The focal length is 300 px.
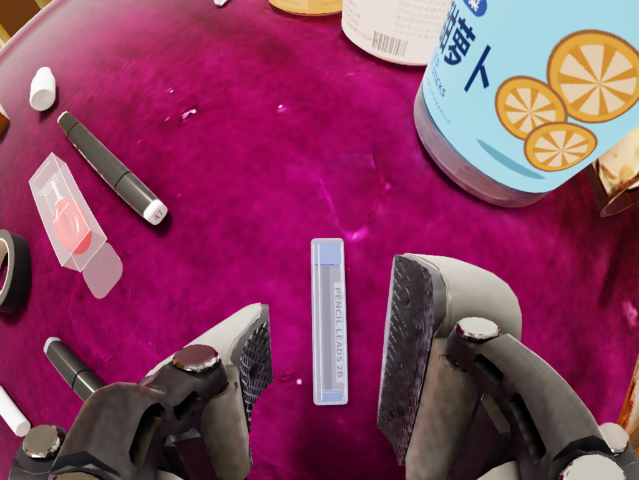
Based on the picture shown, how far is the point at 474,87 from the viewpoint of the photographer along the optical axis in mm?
98

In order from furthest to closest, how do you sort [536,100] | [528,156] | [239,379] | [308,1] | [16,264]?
[308,1], [16,264], [528,156], [536,100], [239,379]

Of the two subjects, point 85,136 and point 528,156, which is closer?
point 528,156

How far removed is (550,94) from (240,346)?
0.120 m

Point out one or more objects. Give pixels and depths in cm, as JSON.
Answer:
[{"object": "small white dropper bottle", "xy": [40, 99], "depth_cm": 16.7}, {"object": "clear box", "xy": [70, 211], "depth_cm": 13.2}, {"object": "black marker", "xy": [108, 166], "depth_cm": 14.2}, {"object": "black tape roll", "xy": [14, 301], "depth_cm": 12.5}, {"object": "pencil lead case", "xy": [326, 341], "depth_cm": 12.4}]

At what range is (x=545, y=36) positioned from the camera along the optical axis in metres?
0.058

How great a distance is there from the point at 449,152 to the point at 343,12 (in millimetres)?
131

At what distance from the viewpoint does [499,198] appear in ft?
0.451

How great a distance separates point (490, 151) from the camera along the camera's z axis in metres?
0.113

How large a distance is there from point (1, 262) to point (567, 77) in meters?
0.340

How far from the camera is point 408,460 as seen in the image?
0.186 ft

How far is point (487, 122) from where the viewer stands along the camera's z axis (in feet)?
0.339

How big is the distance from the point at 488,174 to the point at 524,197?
28 mm

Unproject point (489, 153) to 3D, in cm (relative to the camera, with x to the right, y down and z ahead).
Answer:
(7.5, -3.8, 11.5)

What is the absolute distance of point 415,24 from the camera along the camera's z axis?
141 millimetres

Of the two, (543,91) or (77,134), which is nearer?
(543,91)

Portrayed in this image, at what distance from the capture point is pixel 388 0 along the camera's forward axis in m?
0.131

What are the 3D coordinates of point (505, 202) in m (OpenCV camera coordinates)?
(0.100, -0.020, 0.140)
